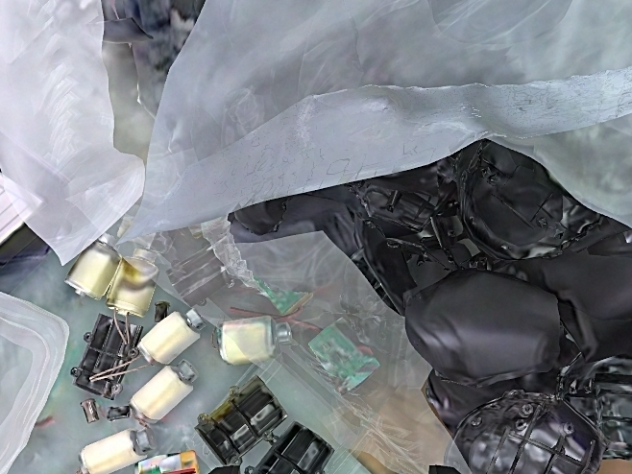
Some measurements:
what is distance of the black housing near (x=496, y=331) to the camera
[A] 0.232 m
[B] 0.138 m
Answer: [A] 0.232 m
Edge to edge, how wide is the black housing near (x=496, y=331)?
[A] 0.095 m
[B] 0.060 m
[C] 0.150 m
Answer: [B] 0.060 m
